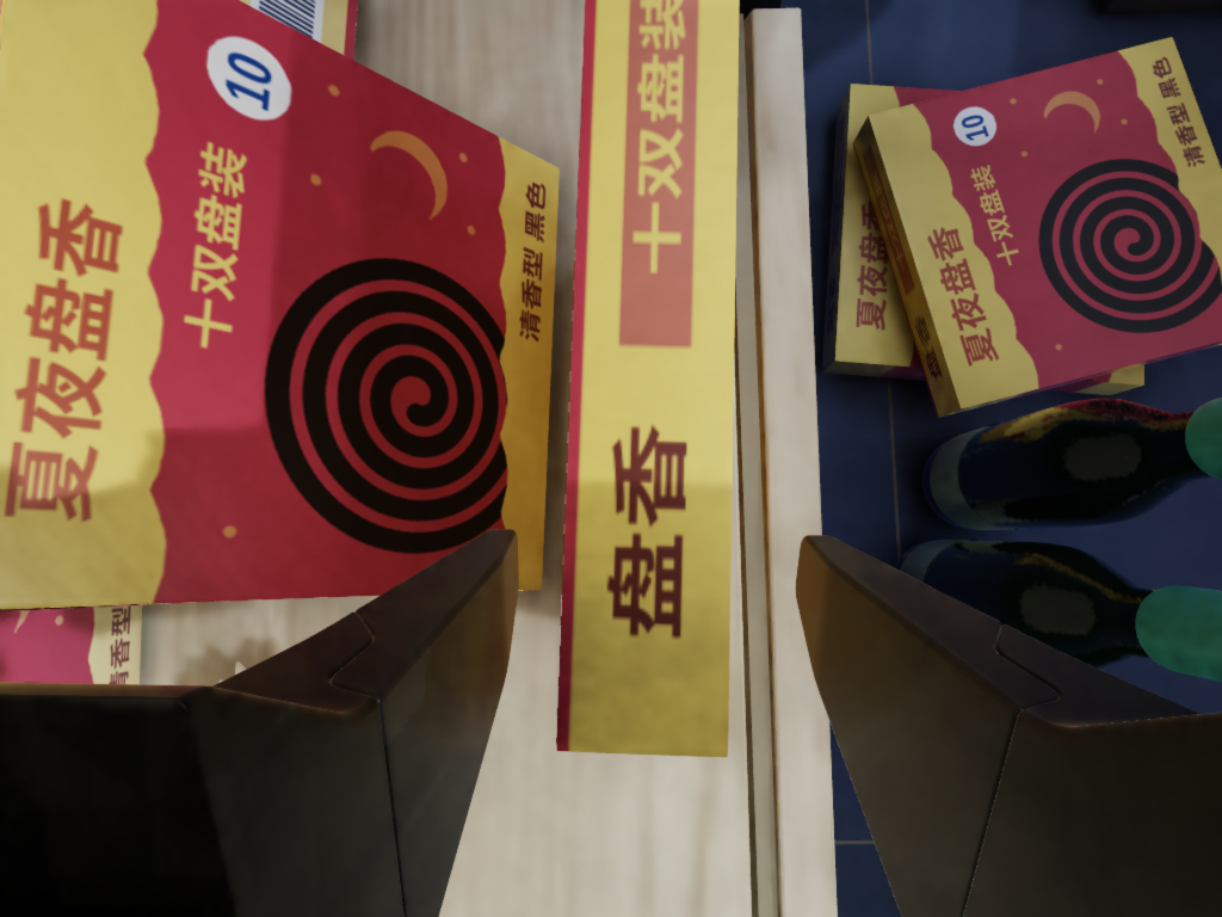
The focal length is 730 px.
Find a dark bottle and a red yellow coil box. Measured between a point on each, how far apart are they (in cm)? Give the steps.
Dark bottle: pixel (1068, 481), depth ≈ 23.1 cm
Red yellow coil box: pixel (643, 301), depth ≈ 10.3 cm
Difference across the image ≈ 14.3 cm
Depth difference = 23.1 - 10.3 = 12.8 cm
Straight-line distance = √(difference across the image² + depth difference²) = √(14.3² + 12.8²) = 19.2 cm
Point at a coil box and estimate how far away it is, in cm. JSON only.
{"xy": [858, 297], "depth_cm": 32.6}
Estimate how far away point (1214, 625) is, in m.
0.161
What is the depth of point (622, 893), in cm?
22.2
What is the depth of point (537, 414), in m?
0.218
